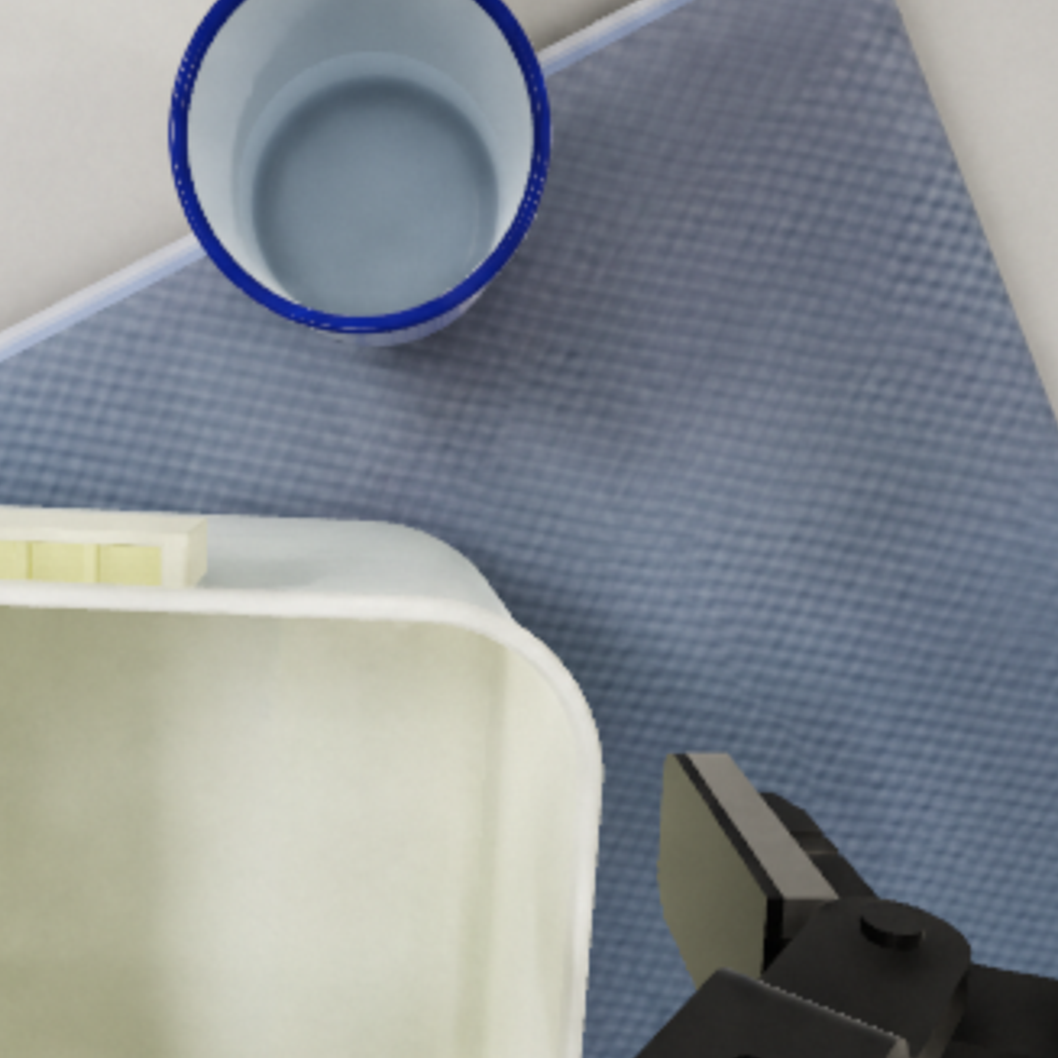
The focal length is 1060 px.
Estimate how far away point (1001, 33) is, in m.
0.300
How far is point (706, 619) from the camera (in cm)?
30.7
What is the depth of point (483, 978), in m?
0.314
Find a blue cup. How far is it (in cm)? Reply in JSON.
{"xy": [325, 163], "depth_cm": 28.3}
